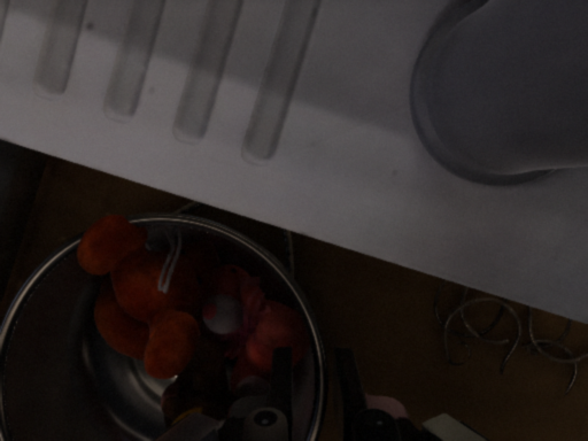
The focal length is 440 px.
[request] Looking at this photo, what's the depth of the orange plush toy at (156, 307)? Answer in a sentence.
[reply] That's 0.162m.
[request] Looking at this photo, what's the depth of the surface at (528, 124)? Answer in a sentence.
[reply] That's 0.072m.
[request] Looking at this photo, what's the depth of the surface at (86, 269)? Answer in a sentence.
[reply] That's 0.156m.
[request] Looking at this photo, what's the depth of the surface at (557, 258)? Answer in a sentence.
[reply] That's 0.117m.
[request] Looking at this photo, what's the depth of the surface at (140, 5)? Answer in a sentence.
[reply] That's 0.110m.
[request] Looking at this photo, what's the depth of the surface at (425, 233)? Answer in a sentence.
[reply] That's 0.116m.
[request] Distance of the surface at (439, 85) from camera < 0.04m?
[reply] no
